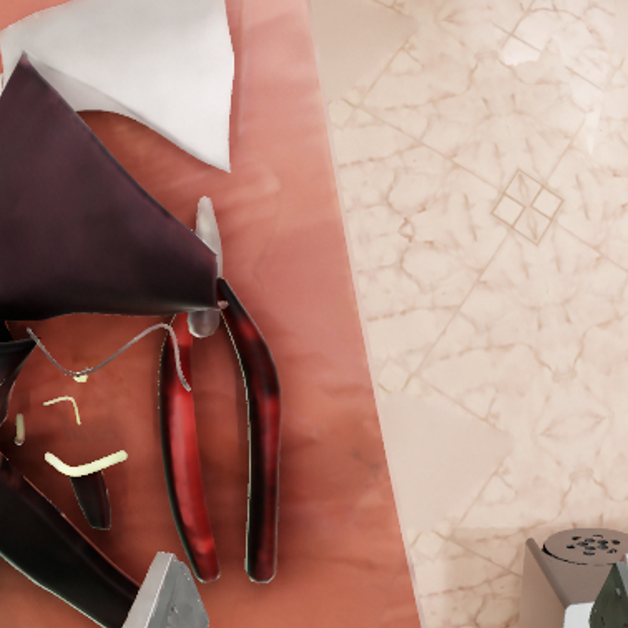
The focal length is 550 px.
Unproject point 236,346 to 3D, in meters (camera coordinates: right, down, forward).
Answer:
(-0.027, 0.011, 0.189)

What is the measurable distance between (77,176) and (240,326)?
3.20 inches

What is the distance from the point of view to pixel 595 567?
71.2 cm

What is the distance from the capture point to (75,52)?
7.78 inches

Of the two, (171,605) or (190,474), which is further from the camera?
(190,474)

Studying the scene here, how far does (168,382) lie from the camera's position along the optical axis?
0.189 metres

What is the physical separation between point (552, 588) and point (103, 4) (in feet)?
2.778

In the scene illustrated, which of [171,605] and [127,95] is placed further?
[127,95]

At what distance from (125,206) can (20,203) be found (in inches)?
1.81

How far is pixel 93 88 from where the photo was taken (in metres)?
0.206

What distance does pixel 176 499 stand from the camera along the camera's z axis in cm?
18.8

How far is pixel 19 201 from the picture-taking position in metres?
0.182

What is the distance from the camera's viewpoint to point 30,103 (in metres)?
0.193

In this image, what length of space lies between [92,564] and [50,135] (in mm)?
165

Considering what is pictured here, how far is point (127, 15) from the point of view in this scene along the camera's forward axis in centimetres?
18.8

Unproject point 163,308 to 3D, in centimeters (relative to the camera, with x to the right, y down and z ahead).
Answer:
(-5.2, -0.2, 18.4)

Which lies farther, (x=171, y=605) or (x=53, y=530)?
(x=53, y=530)

